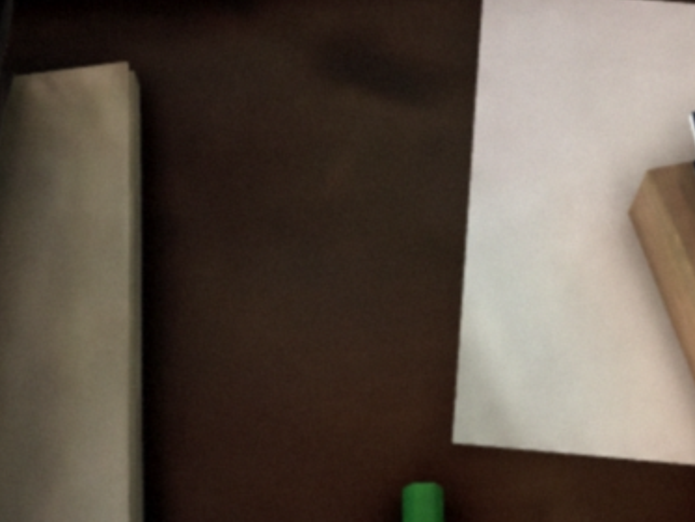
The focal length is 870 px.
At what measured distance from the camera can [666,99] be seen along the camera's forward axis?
0.213 m

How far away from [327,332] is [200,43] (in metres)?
0.089

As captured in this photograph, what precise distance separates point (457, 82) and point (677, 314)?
8.2cm

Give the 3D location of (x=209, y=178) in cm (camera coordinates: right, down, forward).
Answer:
(-3.2, -2.0, 21.0)

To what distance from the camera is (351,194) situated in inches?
8.11

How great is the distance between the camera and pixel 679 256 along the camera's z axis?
0.571 ft

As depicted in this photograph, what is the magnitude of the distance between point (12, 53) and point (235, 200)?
75 millimetres

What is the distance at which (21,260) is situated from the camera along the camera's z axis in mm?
194

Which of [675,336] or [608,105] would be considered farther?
[608,105]

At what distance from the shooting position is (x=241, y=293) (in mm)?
195

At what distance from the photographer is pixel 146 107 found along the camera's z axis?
0.221m

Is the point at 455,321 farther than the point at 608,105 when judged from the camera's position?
No

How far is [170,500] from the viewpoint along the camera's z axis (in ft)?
0.575

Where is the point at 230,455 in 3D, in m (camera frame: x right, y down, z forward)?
(-0.023, 0.039, 0.179)

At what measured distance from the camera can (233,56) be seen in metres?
0.227

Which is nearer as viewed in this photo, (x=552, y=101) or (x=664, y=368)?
(x=664, y=368)

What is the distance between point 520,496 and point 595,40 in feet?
0.400

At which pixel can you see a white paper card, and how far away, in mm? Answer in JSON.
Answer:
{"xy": [621, 81], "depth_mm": 216}
